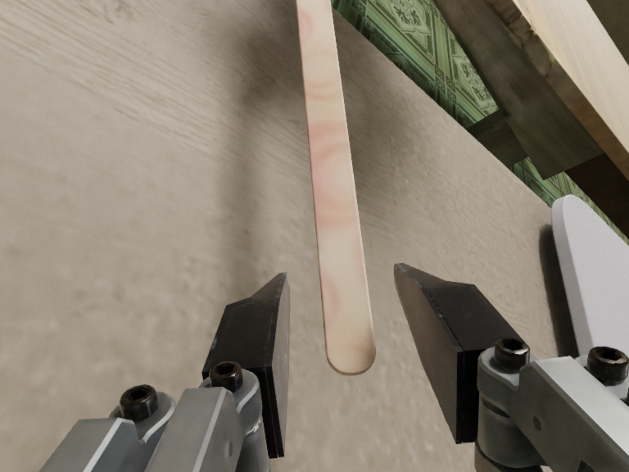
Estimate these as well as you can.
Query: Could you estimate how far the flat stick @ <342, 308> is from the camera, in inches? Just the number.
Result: 5.1
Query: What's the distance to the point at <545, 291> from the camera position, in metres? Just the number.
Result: 0.350
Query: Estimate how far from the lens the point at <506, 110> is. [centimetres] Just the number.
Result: 55.2
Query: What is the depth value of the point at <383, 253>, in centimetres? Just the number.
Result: 23.0
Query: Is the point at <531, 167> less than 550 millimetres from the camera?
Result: No
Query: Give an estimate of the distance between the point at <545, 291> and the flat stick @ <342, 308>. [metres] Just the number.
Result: 0.281
